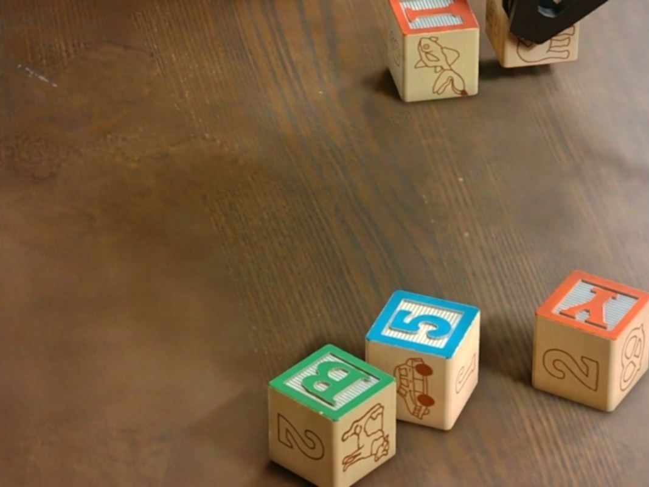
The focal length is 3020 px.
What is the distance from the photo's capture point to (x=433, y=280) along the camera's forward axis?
1.051 m

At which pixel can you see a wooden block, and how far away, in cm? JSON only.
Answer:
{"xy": [437, 386], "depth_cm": 97.1}

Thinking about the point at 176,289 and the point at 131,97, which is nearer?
the point at 176,289

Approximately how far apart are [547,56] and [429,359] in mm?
220

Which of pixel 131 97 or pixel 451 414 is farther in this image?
pixel 131 97

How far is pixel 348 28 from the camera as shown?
119.4 cm

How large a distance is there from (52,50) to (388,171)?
0.157 meters

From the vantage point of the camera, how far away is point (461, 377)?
97.9 cm

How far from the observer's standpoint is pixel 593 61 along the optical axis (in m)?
1.172

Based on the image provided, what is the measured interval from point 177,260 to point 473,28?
0.156 meters

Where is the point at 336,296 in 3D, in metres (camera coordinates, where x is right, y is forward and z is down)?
(0.004, 1.043, 0.018)

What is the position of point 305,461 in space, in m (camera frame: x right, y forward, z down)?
(-0.006, 0.955, 0.069)

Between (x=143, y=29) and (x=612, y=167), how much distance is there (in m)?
0.205

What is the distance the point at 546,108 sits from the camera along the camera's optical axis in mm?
1144

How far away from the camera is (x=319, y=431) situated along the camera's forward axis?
943mm

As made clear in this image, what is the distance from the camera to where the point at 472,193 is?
1.096 meters

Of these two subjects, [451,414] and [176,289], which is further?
[176,289]

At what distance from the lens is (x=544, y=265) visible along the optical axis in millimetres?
1058
